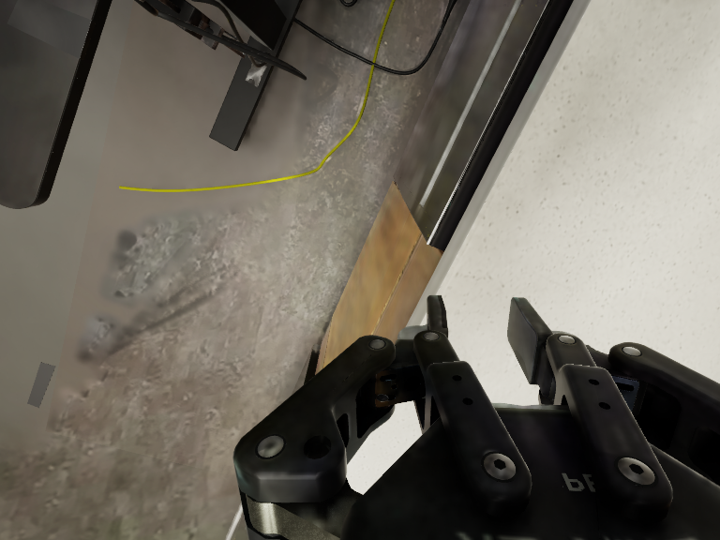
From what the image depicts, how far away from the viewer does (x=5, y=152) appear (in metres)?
0.31

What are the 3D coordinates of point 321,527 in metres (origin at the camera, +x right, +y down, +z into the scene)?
(-0.007, 0.050, 0.072)

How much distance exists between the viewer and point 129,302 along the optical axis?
4.060 feet

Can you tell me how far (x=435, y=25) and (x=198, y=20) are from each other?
2.738 ft

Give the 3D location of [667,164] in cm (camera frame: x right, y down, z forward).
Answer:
(21.8, -7.5, 23.2)

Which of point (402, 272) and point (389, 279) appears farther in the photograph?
point (389, 279)

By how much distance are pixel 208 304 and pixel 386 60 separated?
91.4cm

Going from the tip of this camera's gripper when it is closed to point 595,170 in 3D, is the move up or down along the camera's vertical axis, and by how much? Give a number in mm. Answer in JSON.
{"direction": "up", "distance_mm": 91}

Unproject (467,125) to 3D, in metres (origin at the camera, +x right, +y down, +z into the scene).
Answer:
(0.108, -0.144, 0.348)

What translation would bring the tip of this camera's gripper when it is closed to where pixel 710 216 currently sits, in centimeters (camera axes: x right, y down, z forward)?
(21.0, -6.2, 8.0)

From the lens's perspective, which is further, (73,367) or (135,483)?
(135,483)

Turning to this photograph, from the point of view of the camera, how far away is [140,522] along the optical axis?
157.3 centimetres

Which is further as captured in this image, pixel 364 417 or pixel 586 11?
pixel 586 11

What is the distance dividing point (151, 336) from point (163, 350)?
0.200ft

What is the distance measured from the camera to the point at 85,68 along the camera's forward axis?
0.30 m

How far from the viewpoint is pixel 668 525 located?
0.06 meters

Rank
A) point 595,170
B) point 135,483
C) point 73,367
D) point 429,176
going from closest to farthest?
point 595,170 < point 429,176 < point 73,367 < point 135,483

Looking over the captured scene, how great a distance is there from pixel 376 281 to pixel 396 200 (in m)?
0.23

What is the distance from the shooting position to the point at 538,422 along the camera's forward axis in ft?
0.28

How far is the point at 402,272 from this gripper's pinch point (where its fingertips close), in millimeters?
323

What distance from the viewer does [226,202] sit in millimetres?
1122

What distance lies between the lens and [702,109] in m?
0.22

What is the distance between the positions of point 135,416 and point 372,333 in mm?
1263

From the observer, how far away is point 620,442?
6.8 cm

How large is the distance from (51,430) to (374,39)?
168.5 centimetres

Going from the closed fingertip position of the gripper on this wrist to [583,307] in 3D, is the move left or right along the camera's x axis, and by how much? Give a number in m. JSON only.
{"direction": "right", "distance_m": 0.126}

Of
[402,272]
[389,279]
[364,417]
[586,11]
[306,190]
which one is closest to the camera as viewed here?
[364,417]
